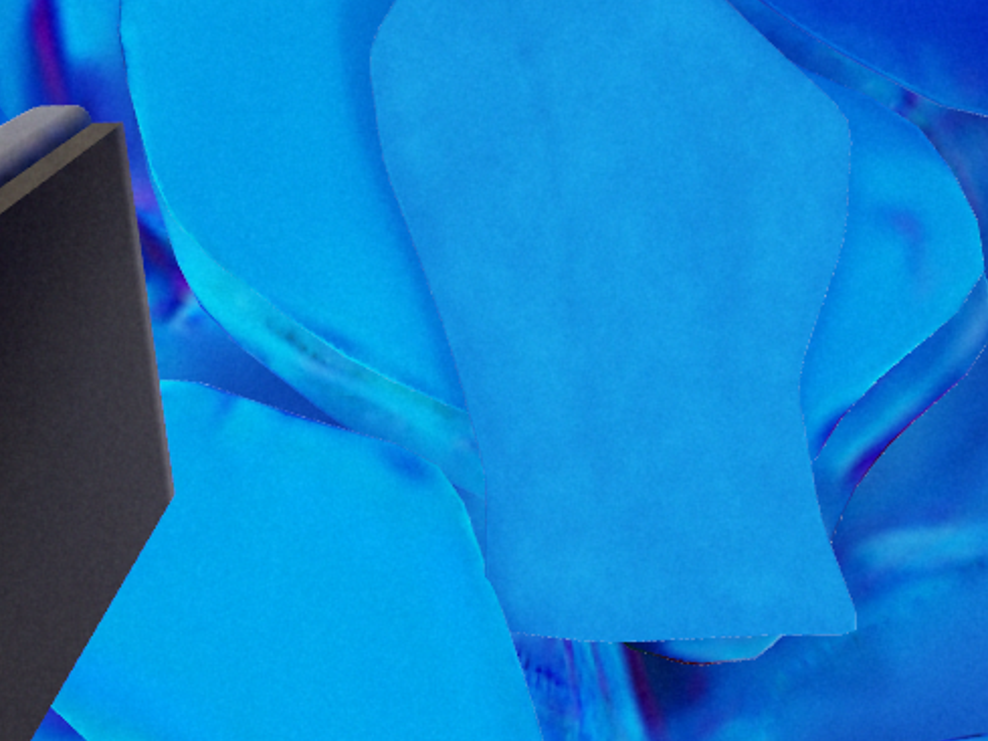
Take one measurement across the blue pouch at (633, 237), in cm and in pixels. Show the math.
Real size ~ 5.4 cm
Endpoints: (414, 246), (844, 229)
Size in pixels = sqrt((844 - 414)**2 + (246 - 229)**2) = 430 px
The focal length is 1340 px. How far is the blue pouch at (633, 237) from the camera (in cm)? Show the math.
Distance = focal length * real size / size in pixels = 1340 * 5.4 / 430 = 16.8 cm
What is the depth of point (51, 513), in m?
0.076
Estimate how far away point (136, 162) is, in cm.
18.7
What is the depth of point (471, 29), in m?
0.170
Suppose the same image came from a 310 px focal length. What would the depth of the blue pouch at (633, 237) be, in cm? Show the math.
Distance = focal length * real size / size in pixels = 310 * 5.4 / 430 = 3.9 cm
